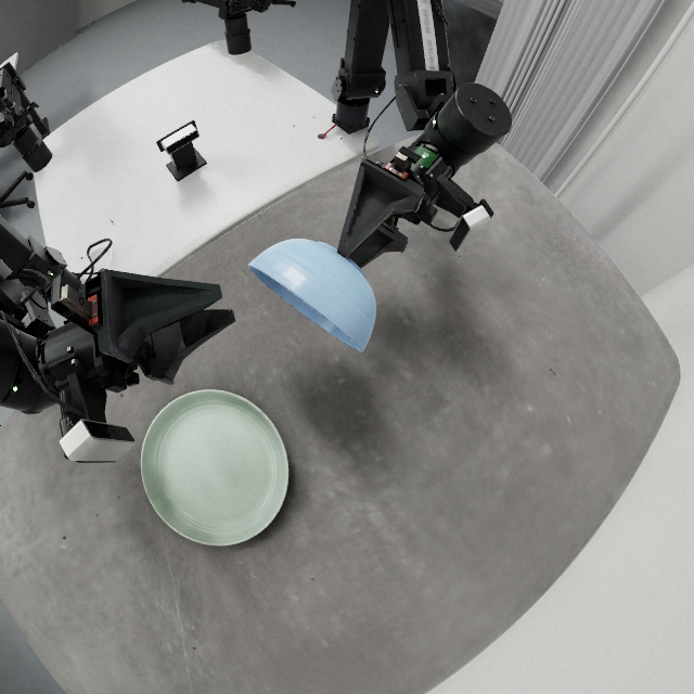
Along the viewing direction, how far away is the blue bowl at (320, 264), in inches?
Answer:
10.4 inches
9 inches — is the green plate at (243, 479) closer than that to the camera? Write 1 for yes and 0 for no.
Answer:
0
camera to the spot at (594, 381) distance pls
I need it in inches.
Answer:
18.7 inches
Is the spot at (673, 411) nearer to the camera than the spot at (88, 595), or the other way round?
Answer:
the spot at (88, 595)
For the spot at (251, 299) and the spot at (195, 452), which is farther from the camera?
Answer:
the spot at (251, 299)
Let me know the depth of the spot at (447, 337). I need it in inches.
Answer:
18.9 inches
What's the depth to the spot at (206, 568), in inches?
Answer:
14.5 inches
